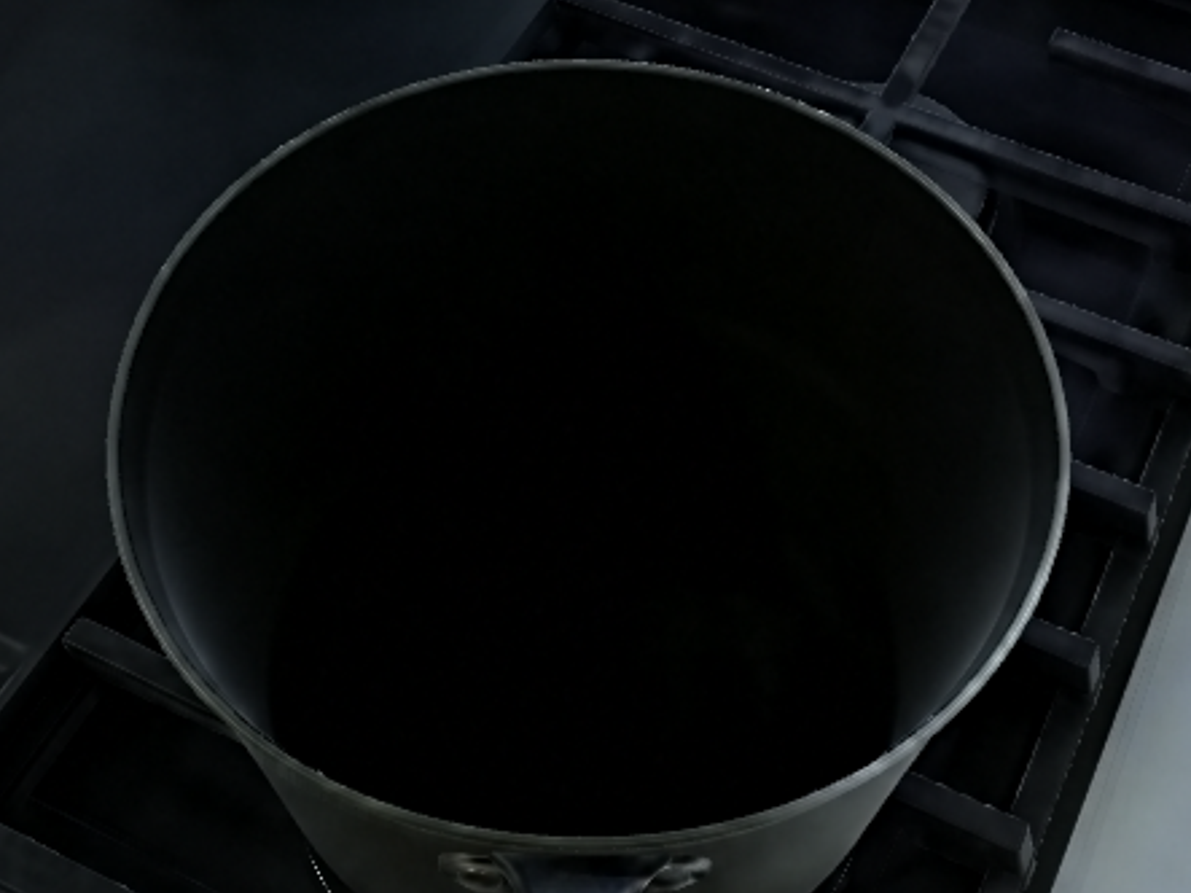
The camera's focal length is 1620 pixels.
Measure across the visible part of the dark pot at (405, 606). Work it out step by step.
Real size: about 16.8 cm
Endpoints: (108, 454), (859, 839)
Size in pixels = sqrt((859 - 108)^2 + (839 - 454)^2) = 844 px
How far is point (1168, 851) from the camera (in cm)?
45.1
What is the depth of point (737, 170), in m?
0.38
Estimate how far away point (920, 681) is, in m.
0.39
